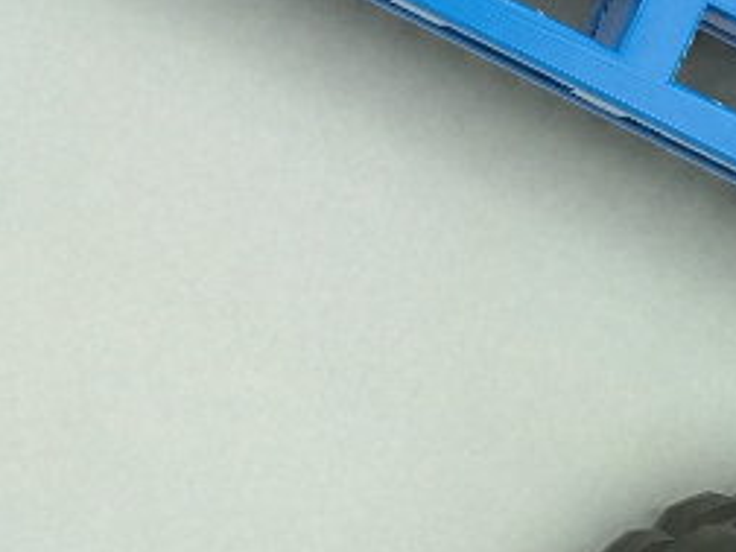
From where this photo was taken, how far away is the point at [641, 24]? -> 0.137 metres
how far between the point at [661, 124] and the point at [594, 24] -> 0.008 metres
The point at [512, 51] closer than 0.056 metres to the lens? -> no
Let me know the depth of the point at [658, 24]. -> 0.137 metres
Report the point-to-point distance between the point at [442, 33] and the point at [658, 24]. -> 0.012 metres
